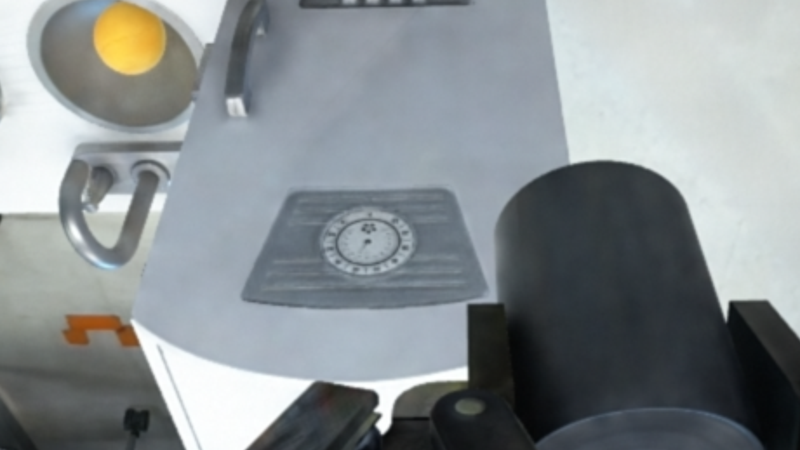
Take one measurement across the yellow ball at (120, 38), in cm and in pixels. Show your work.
Actual size ≈ 6.3 cm
Edge pixels: (93, 38), (165, 38)
Size in pixels = 165 - 93 = 72 px
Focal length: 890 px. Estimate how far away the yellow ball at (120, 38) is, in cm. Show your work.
Distance from the camera = focal length * actual size / size in pixels = 890 * 6.3 / 72 = 77.9 cm
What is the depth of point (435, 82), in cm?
62.8
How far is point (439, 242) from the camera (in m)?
0.521
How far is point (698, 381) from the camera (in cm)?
14.1
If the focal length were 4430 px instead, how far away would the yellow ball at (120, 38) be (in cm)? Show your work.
Distance from the camera = focal length * actual size / size in pixels = 4430 * 6.3 / 72 = 387.6 cm
